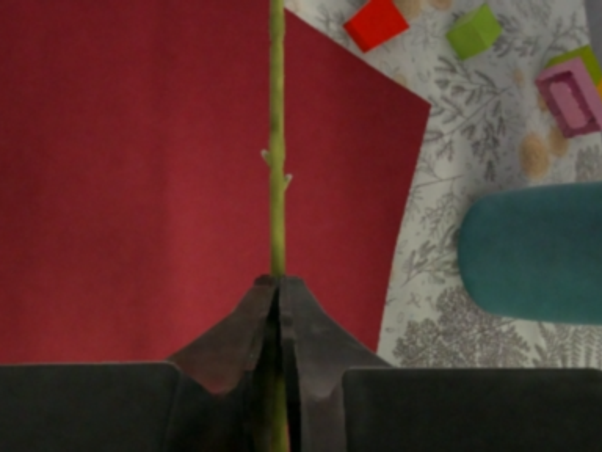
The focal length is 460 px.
Operator: The teal vase located at (585,253) and the spot at (482,201): which is further from the camera?
Robot: The spot at (482,201).
Operator: Of the red block located at (377,24) and the spot at (16,375), which has the smaller depth?
Robot: The spot at (16,375).
Operator: What distance is the light green cube located at (463,33) from the camera at?
Robot: 34.9 cm.
Operator: Farther one, the spot at (373,262) or the spot at (58,256)?
Robot: The spot at (373,262).
